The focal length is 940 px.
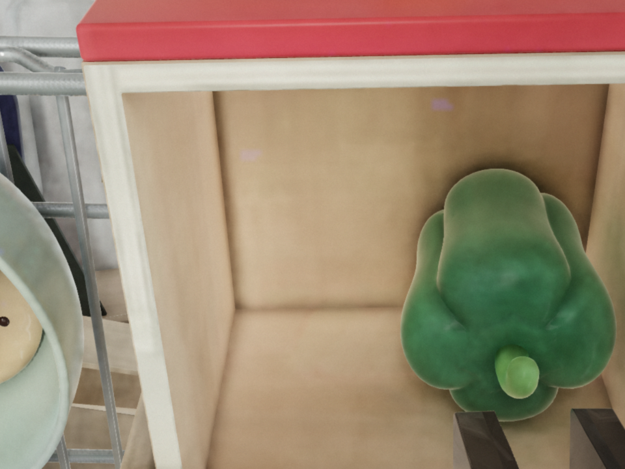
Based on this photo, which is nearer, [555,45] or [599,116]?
[555,45]

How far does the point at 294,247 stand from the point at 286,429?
5.5 cm

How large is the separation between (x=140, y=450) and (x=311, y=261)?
0.081m

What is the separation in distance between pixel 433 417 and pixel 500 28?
0.122 meters

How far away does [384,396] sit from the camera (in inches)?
9.65

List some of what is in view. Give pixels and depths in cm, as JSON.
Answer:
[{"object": "green pepper", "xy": [506, 333], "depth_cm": 21.0}]

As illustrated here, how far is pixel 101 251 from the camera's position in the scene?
31.53 inches

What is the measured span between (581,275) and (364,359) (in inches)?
2.78

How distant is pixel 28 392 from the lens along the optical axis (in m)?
0.290

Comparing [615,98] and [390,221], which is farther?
[390,221]

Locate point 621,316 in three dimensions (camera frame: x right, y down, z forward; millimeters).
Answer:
(76, 20, 228)

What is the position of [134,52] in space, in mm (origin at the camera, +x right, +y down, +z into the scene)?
(-28, -28, 148)

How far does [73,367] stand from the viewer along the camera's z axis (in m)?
0.248

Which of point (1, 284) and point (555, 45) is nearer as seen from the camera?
point (555, 45)

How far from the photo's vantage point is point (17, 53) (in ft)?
0.887

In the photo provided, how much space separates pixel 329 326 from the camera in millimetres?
271

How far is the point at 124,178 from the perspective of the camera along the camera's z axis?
0.160 metres

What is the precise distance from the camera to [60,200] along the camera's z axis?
0.776 m
